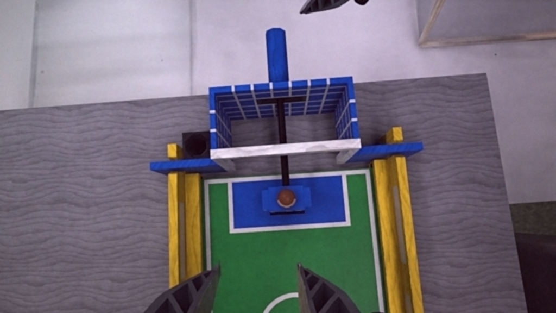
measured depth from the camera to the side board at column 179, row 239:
9.8 inches.
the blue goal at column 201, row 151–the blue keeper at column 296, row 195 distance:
3.7 inches.
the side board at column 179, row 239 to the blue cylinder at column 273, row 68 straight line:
5.3 inches.
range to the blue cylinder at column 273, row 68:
10.0 inches.
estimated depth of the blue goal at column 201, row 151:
11.4 inches.
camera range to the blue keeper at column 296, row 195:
9.3 inches.
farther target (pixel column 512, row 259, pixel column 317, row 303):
Pixel column 512, row 259.
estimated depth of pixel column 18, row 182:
11.6 inches.
